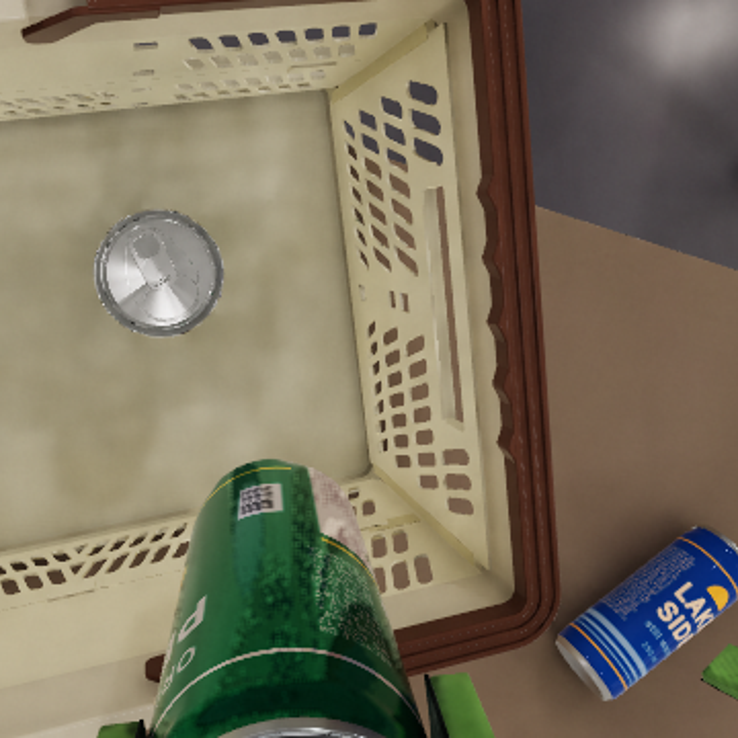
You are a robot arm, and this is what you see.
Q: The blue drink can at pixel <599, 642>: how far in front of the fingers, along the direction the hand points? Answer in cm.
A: Approx. 31.5 cm.
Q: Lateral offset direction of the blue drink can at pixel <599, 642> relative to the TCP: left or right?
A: Right.
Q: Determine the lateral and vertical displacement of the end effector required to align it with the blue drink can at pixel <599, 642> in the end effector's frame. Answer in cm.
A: 22.2 cm right, 17.9 cm down.
